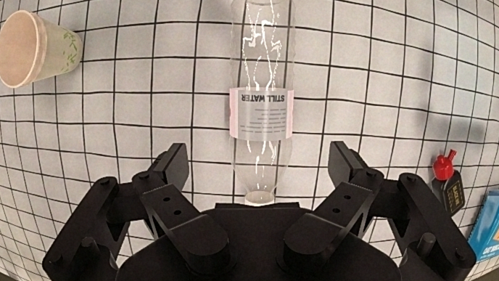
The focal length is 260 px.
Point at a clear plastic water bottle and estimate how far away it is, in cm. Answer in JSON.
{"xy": [261, 12], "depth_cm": 19.3}
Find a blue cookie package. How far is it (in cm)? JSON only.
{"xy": [496, 224], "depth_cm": 30.0}
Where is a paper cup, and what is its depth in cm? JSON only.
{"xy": [21, 36], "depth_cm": 17.0}
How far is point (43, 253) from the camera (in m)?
0.297
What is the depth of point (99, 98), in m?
0.253
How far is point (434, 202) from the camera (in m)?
0.084
